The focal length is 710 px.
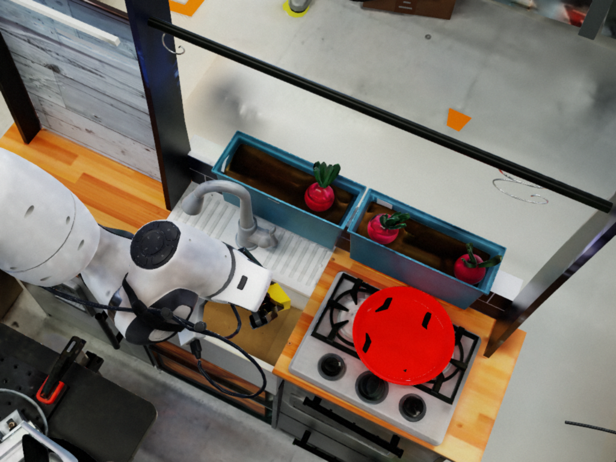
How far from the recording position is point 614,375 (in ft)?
6.214

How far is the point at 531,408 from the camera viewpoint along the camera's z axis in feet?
6.037

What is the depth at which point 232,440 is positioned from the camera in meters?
1.764

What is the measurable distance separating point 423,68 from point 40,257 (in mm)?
1844

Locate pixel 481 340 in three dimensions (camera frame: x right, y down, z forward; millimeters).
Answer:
(323, 203, 1319)

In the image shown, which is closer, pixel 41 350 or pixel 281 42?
pixel 41 350

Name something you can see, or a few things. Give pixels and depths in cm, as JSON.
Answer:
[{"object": "radish plant", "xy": [319, 190], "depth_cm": 125.2}, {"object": "red plate", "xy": [398, 345], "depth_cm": 126.5}, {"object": "grey faucet", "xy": [190, 206], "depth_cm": 123.9}]

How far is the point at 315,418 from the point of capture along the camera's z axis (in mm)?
1495

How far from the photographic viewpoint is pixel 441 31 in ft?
7.972

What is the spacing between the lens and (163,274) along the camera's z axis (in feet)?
2.973

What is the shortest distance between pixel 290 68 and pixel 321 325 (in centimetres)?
124.2

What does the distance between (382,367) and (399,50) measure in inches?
56.00

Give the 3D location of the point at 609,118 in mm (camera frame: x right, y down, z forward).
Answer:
(973, -363, 2293)

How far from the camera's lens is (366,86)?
2.303 metres

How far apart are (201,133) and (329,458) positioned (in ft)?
3.517

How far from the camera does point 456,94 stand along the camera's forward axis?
230.6cm

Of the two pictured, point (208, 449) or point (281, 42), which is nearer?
point (208, 449)

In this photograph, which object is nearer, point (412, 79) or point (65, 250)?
point (65, 250)
